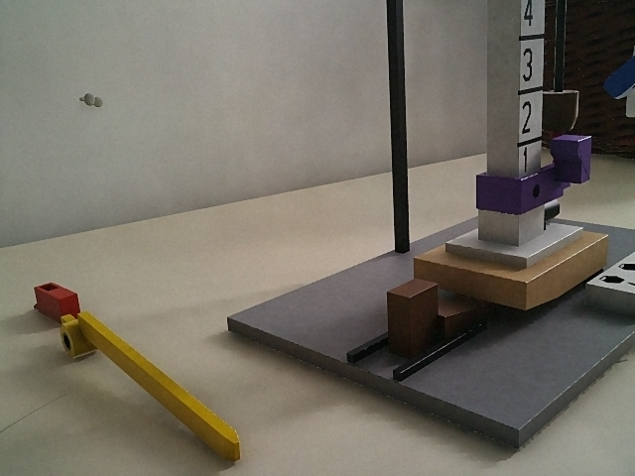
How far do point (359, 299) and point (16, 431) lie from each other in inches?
7.87

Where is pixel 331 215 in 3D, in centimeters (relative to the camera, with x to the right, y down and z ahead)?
(1.4, -2.2, 65.5)

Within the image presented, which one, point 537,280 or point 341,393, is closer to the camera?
point 341,393

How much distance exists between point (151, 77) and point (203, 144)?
8.6 cm

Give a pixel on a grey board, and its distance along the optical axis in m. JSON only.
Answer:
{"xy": [520, 356], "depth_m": 0.329}

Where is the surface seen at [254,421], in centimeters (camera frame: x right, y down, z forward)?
(-2.9, 8.4, 30.7)

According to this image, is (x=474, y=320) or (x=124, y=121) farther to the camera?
(x=124, y=121)

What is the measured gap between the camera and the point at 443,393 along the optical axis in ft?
0.986

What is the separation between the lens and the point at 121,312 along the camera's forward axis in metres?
0.446

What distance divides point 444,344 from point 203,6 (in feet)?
1.563

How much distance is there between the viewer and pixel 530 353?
33.1cm

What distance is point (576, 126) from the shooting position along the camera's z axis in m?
0.869

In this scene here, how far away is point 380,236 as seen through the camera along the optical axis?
577 millimetres

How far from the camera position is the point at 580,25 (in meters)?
0.822

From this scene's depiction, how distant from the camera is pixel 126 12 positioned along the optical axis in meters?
0.637

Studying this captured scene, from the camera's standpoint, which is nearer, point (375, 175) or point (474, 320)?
point (474, 320)

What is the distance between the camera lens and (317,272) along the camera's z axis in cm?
49.9

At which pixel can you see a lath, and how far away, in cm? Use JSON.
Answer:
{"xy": [86, 334], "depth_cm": 37.4}

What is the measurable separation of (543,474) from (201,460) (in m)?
0.136

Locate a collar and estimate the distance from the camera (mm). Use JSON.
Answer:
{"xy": [516, 193], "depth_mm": 372}

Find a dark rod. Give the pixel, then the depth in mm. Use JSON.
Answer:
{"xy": [560, 19], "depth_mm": 399}
